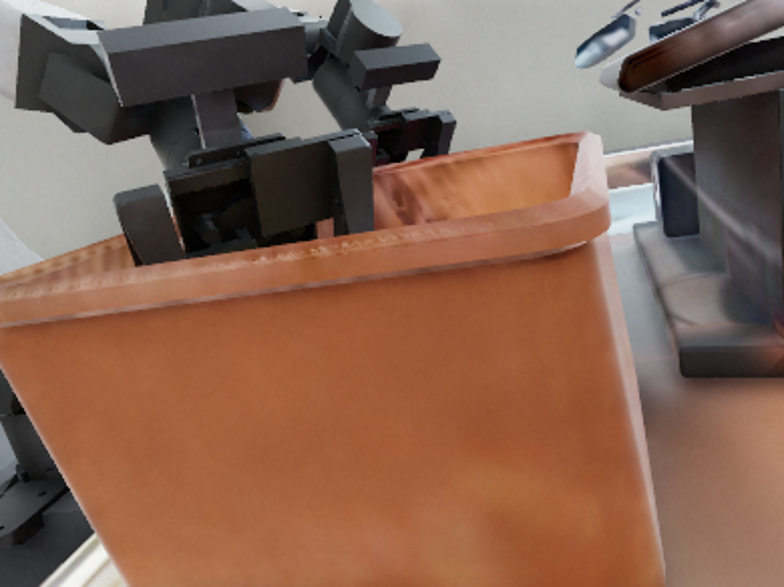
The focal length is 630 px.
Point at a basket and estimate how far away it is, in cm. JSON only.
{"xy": [439, 390], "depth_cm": 24.7}
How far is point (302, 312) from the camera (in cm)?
24.7
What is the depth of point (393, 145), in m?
0.677
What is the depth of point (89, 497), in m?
0.307
